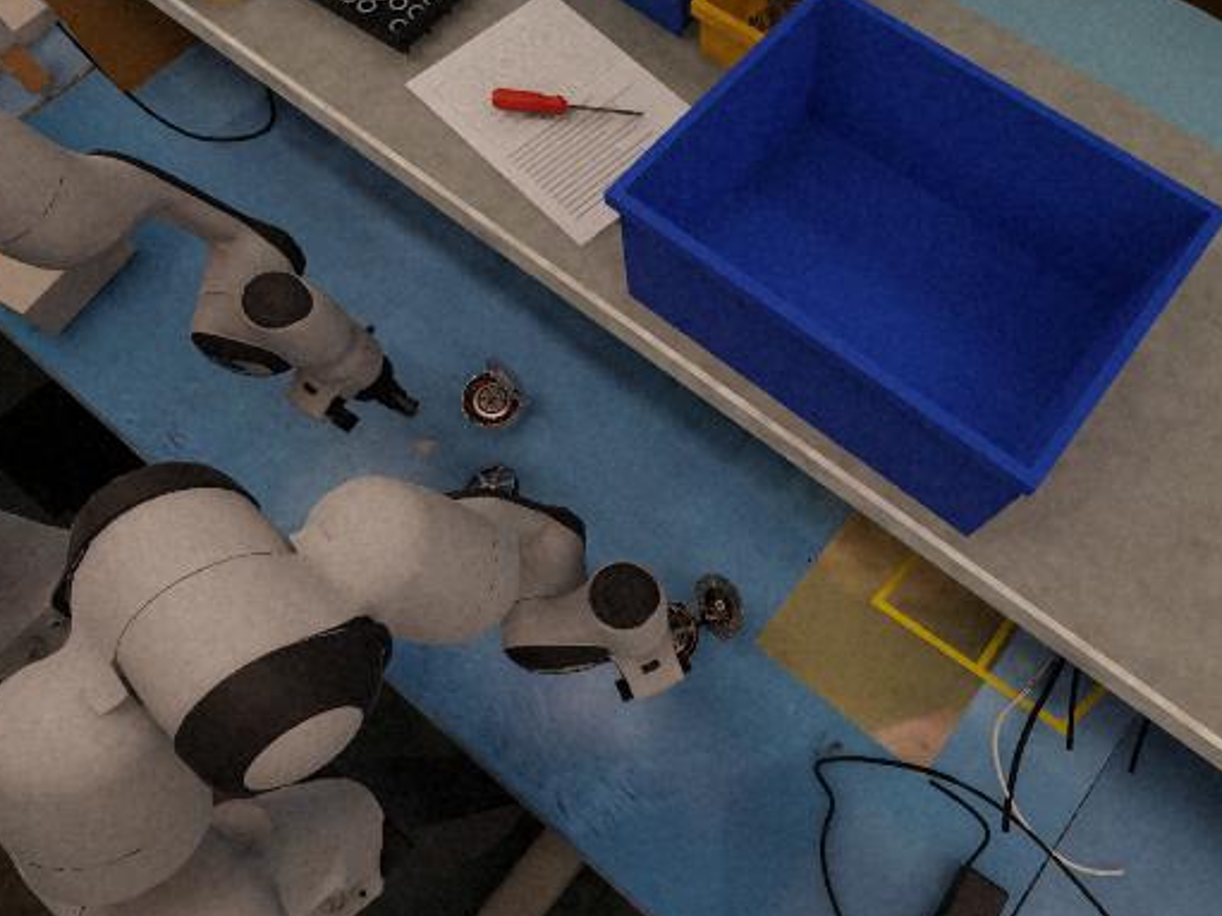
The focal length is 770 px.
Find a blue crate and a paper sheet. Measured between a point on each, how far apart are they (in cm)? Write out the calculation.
Blue crate: pixel (921, 230), depth ≈ 80.9 cm
Paper sheet: pixel (520, 44), depth ≈ 88.6 cm
Difference across the image ≈ 49.9 cm
Depth difference = 88.6 - 80.9 = 7.7 cm
Distance = sqrt(difference across the image^2 + depth difference^2) = sqrt(49.9^2 + 7.7^2) = 50.5 cm
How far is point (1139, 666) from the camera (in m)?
0.676
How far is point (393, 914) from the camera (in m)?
1.723
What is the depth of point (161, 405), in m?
1.253
